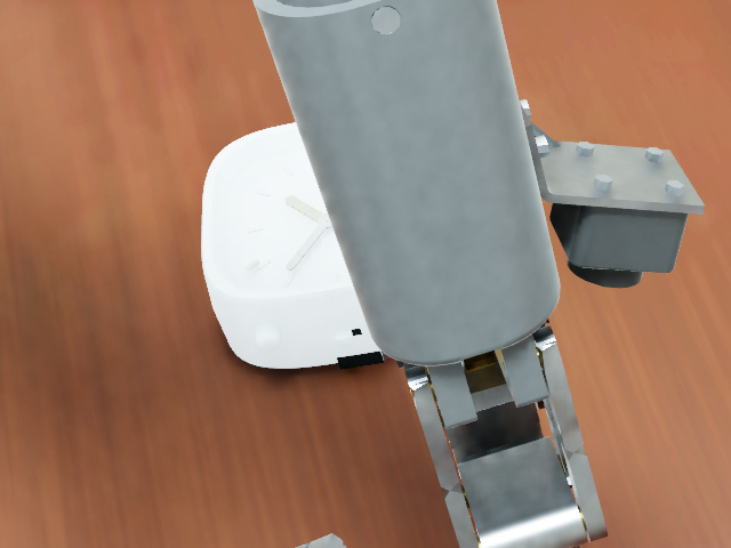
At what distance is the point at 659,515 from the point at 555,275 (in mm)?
220

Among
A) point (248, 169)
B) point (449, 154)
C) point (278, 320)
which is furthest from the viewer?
point (248, 169)

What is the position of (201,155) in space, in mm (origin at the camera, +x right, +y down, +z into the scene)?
(-62, -45, 719)

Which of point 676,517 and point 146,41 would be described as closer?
point 676,517

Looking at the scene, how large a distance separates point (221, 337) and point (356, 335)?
0.194 feet

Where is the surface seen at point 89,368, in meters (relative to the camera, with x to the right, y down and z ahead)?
(-0.097, 0.033, 0.664)

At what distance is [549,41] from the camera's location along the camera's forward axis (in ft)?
2.359

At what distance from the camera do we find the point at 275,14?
1.114 ft

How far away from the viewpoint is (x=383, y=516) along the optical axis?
1.972ft

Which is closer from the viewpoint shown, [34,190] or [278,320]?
[278,320]

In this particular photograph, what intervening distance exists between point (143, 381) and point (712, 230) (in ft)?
0.664

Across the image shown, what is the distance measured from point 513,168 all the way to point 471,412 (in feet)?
0.182

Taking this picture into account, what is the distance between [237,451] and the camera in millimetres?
629

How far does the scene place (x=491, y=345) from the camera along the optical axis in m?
0.374

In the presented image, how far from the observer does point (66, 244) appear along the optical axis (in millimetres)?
704

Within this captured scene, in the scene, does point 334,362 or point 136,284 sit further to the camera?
point 136,284

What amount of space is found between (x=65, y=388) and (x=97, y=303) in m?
0.038

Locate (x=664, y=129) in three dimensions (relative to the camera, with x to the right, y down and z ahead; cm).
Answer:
(10.7, -5.2, 67.9)

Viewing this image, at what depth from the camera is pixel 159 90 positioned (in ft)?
2.448

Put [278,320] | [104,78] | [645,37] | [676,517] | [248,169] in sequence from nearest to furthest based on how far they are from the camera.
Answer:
1. [676,517]
2. [278,320]
3. [248,169]
4. [645,37]
5. [104,78]

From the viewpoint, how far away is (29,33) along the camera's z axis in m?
0.784

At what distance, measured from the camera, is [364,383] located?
2.086ft

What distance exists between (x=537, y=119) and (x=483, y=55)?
1.155 ft
